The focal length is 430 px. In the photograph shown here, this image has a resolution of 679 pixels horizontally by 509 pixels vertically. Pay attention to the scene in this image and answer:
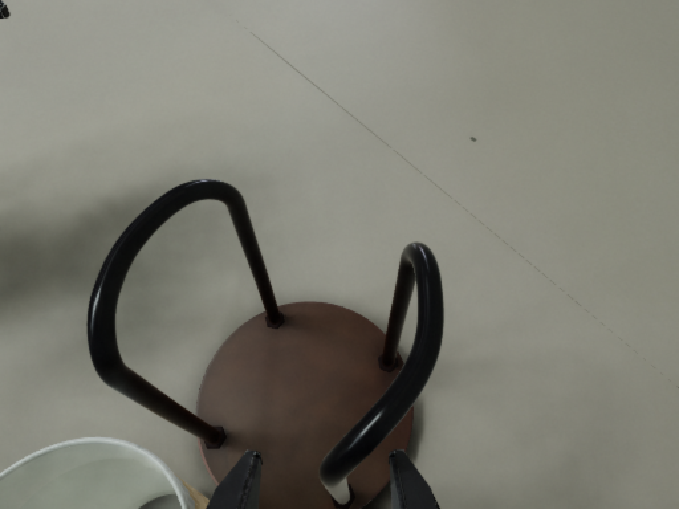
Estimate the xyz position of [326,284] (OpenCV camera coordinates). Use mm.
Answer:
(-7, 18, 250)

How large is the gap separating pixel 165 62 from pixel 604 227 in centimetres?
36.6

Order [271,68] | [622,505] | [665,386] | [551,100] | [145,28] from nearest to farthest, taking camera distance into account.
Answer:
[622,505], [665,386], [551,100], [271,68], [145,28]

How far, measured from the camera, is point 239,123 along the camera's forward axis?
326 mm

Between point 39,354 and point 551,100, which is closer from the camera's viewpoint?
point 39,354

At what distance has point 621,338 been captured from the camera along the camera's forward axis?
0.229 metres

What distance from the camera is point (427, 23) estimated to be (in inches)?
15.61

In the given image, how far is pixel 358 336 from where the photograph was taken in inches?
8.76

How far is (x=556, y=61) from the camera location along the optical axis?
1.187 ft

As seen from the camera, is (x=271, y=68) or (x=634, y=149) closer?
(x=634, y=149)

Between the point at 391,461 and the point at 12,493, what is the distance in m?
0.115

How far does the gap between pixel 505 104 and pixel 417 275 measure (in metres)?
0.277

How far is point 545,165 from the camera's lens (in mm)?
298

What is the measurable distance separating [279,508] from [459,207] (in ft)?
0.654

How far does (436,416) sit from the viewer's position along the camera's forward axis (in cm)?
20.9

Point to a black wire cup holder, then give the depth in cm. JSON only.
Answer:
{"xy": [314, 434], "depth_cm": 19.7}

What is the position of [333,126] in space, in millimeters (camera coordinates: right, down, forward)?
(-5, -97, 323)

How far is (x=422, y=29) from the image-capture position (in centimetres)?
39.1
